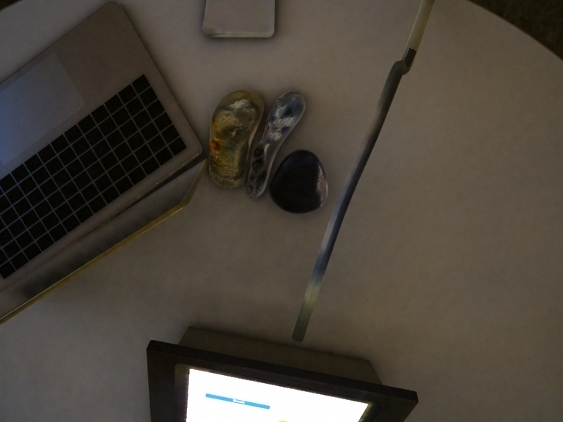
Measured from the camera, the farther of point 495,17 and point 259,378 is point 495,17.
Measured from the camera, the farther of point 371,69 and point 32,283 is point 371,69.
The direct distance between the silver laptop seen at 73,125 and point 371,69 works out to 376 mm.
In camera coordinates, the silver laptop seen at 73,125 has a depth of 464 mm.
Point 325,365 is at a depth of 471 mm.
The distance between the camera and point 445,220 comes out to 495 mm.
